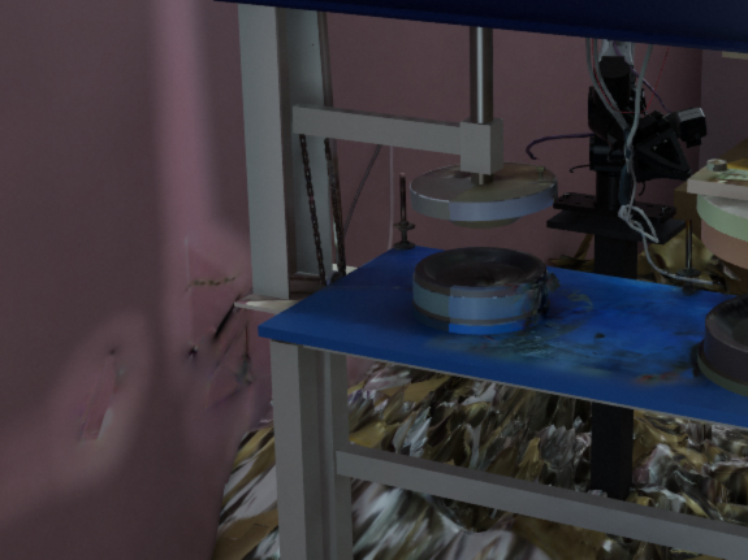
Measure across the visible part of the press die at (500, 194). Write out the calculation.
Physical size ~ 21.2 cm
Endpoints: (409, 199), (557, 191)
Size in pixels = sqrt((557 - 409)**2 + (199 - 191)**2) = 148 px
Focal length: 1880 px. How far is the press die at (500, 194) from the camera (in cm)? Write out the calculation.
Depth = focal length * physical size / size in pixels = 1880 * 21.2 / 148 = 269.3 cm
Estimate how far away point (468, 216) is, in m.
2.636
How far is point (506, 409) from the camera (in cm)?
344.9
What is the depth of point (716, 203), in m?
2.453
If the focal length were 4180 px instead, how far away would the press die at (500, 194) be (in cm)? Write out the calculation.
Depth = focal length * physical size / size in pixels = 4180 * 21.2 / 148 = 598.8 cm
